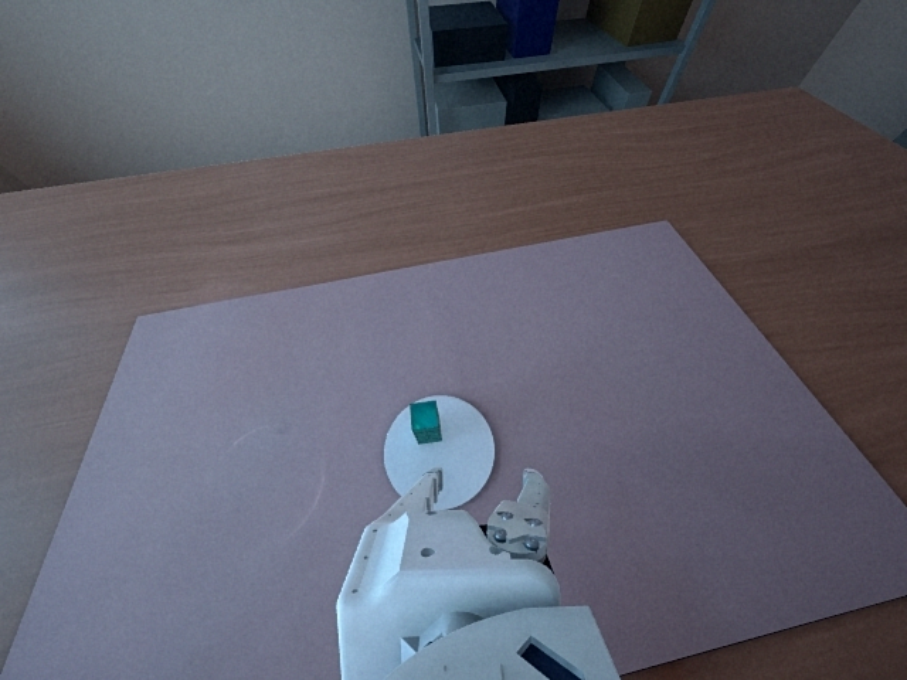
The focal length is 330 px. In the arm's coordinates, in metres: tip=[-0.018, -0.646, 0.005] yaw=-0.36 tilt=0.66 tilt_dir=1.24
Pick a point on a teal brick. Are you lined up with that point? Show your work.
Teal brick: pixel (421, 425)
Spot straight below the gripper: (465, 487)
Error right in the image: about -0.031 m
Error up in the image: about 0.034 m
Image right, in the arm's axes = (cos(yaw), sin(yaw)) = (cos(-0.36), sin(-0.36)) = (0.936, -0.352)
Image up, in the arm's axes = (-sin(yaw), cos(yaw)) = (0.352, 0.936)
Move = error right * image right + error up * image up = -0.031 * (0.936, -0.352) + 0.034 * (0.352, 0.936) = (-0.017, 0.043) m
Target = tip + move = (-0.018, -0.646) + (-0.017, 0.043) = (-0.035, -0.603) m
Distance to move = sqrt((-0.017)^2 + 0.043^2) = 0.046 m
Lined up (within 0.02 m)? 0.046 >= 0.02, so no
